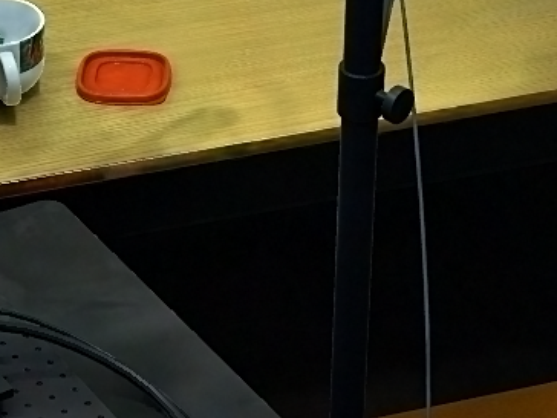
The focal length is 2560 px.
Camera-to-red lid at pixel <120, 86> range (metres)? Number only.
3.05

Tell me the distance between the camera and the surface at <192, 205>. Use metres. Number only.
4.12

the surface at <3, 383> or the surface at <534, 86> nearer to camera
surface at <3, 383>

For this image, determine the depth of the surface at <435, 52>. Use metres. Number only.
3.15

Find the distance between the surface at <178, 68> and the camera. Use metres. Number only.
3.11

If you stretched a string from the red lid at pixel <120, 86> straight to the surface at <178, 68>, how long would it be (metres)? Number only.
0.09

